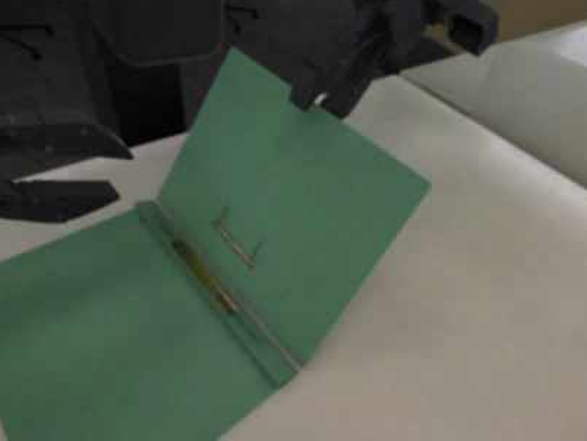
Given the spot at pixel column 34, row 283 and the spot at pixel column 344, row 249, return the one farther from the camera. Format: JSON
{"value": "spot at pixel column 34, row 283"}
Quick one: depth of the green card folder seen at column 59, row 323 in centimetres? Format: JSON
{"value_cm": 50}
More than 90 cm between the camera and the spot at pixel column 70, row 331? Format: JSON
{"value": false}
